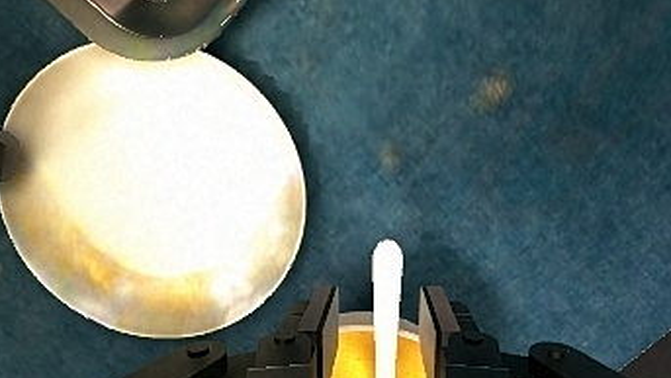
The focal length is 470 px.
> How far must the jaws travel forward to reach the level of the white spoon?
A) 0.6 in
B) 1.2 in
B
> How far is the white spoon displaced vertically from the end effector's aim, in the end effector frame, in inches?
down: 0.6 in
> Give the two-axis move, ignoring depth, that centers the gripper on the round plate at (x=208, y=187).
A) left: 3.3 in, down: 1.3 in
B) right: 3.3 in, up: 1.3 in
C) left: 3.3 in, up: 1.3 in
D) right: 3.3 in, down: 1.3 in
C
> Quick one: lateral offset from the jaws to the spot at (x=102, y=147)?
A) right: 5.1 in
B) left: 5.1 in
B
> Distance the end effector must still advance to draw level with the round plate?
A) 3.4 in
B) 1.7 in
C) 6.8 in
A
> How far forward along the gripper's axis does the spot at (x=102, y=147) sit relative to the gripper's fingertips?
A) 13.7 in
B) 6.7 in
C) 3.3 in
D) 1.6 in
C
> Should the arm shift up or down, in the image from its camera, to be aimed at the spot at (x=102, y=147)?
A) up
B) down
A
